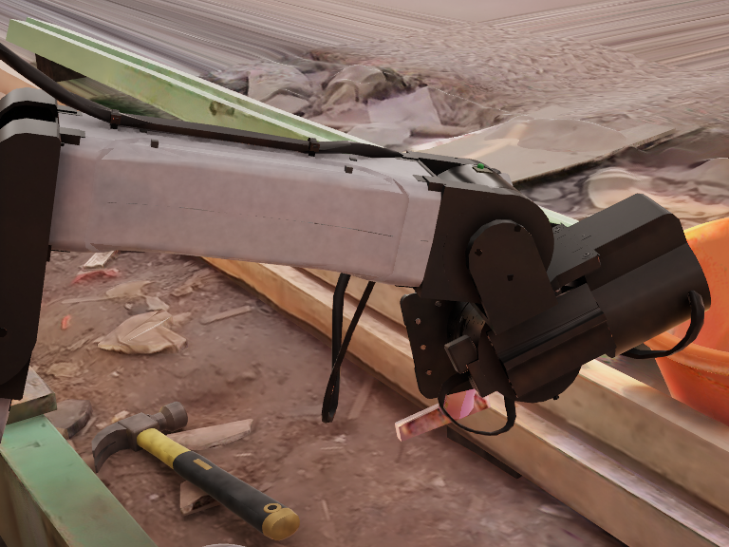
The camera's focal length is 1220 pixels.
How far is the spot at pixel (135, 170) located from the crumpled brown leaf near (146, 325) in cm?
82.3 cm
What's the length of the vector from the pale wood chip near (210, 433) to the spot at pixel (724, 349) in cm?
48.5 cm
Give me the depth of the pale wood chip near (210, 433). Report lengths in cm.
117.5 cm
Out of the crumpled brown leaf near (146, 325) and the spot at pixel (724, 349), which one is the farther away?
the crumpled brown leaf near (146, 325)
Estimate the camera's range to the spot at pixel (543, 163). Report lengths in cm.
168.2 cm
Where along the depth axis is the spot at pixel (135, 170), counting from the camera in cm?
54.3 cm
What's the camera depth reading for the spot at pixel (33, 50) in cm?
256.8 cm
